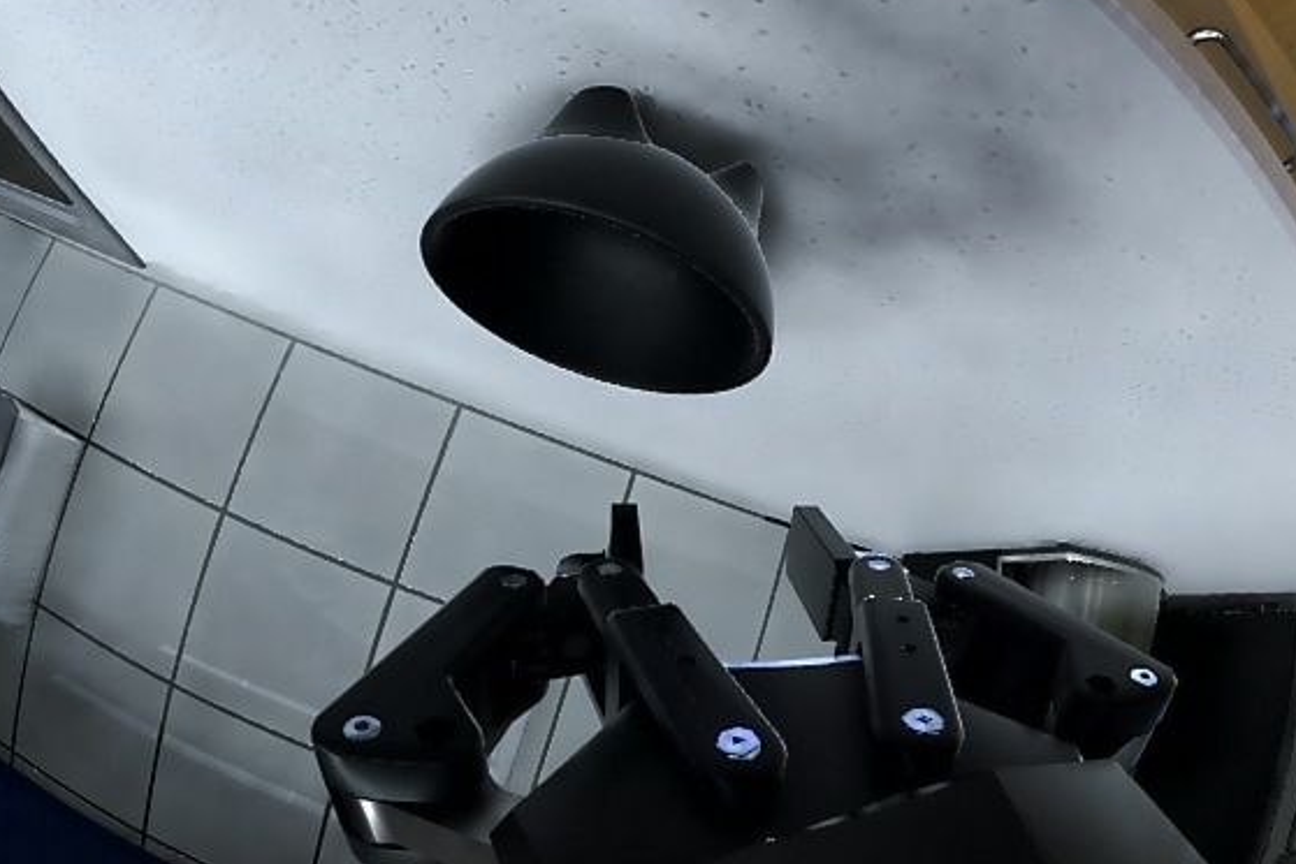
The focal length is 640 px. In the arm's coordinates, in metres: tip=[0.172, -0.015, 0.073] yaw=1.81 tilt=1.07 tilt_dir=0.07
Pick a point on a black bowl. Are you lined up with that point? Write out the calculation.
Black bowl: at (580, 265)
Spot straight below the gripper: (763, 347)
Gap right in the picture ≈ -0.073 m
Gap up in the picture ≈ -0.054 m, ignoring height (the point only appears above the landing spot because of the viewpoint)
Picture right, in the arm's axes = (cos(yaw), sin(yaw)) = (cos(1.81), sin(1.81)) = (-0.237, 0.972)
Picture up, in the arm's axes = (-sin(yaw), cos(yaw)) = (-0.972, -0.237)
Move = gap right × picture right + gap up × picture up = -0.073 × (-0.237, 0.972) + (-0.054) × (-0.972, -0.237) = (0.070, -0.058) m
New position = tip + move = (0.172, -0.015) + (0.070, -0.058) = (0.242, -0.073) m
Length of the move = √(0.070² + (-0.058)²) = 0.091 m
Lined up (within 0.02 m)? 0.091 ≥ 0.02, so no
